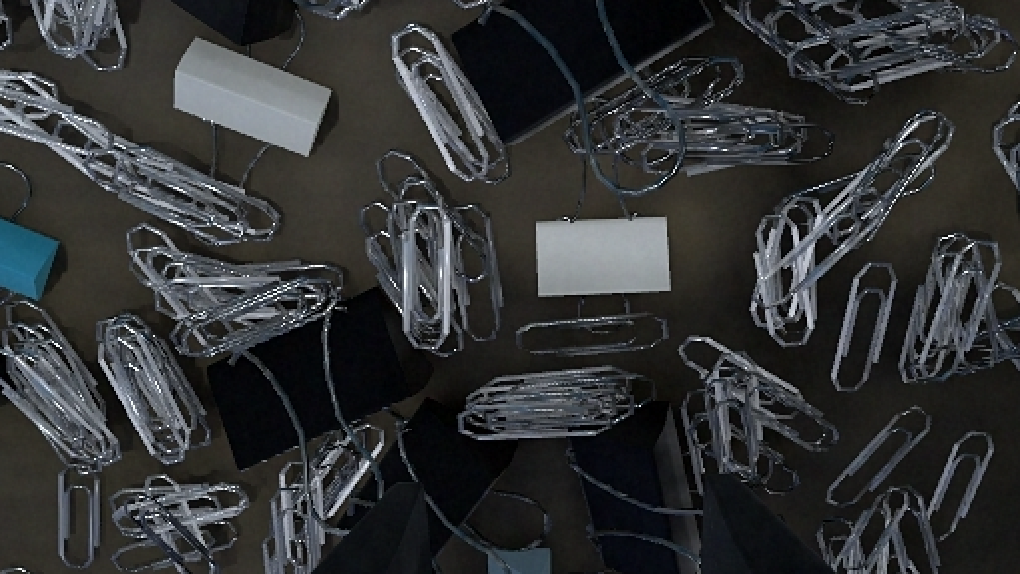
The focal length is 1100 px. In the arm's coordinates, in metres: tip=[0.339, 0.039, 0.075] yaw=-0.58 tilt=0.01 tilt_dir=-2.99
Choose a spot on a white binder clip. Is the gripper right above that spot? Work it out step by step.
White binder clip: at (618, 268)
Where the gripper would land: (561, 265)
Error right in the picture ≈ 0.009 m
Error up in the picture ≈ 0.000 m
Picture right, in the arm's axes = (cos(yaw), sin(yaw)) = (cos(-0.58), sin(-0.58)) = (0.836, -0.548)
Picture up, in the arm's axes = (-sin(yaw), cos(yaw)) = (0.548, 0.836)
Move = error right · picture right + error up · picture up = 0.009 · (0.836, -0.548) + 0.000 · (0.548, 0.836) = (0.008, -0.005) m
Goal = tip + move = (0.339, 0.039) + (0.008, -0.005) = (0.347, 0.034) m
Length of the move = √(0.008² + (-0.005)²) = 0.009 m
Lined up (within 0.02 m)? 0.009 < 0.02, so yes
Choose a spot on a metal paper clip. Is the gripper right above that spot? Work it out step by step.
Metal paper clip: at (311, 537)
Where the gripper would land: (561, 265)
Error right in the picture ≈ -0.045 m
Error up in the picture ≈ -0.051 m
Picture right, in the arm's axes = (cos(yaw), sin(yaw)) = (cos(-0.58), sin(-0.58)) = (0.836, -0.548)
Picture up, in the arm's axes = (-sin(yaw), cos(yaw)) = (0.548, 0.836)
Move = error right · picture right + error up · picture up = -0.045 · (0.836, -0.548) + (-0.051) · (0.548, 0.836) = (-0.066, -0.018) m
Goal = tip + move = (0.339, 0.039) + (-0.066, -0.018) = (0.273, 0.021) m
Length of the move = √((-0.066)² + (-0.018)²) = 0.068 m
Lined up (within 0.02 m)? 0.068 ≥ 0.02, so no
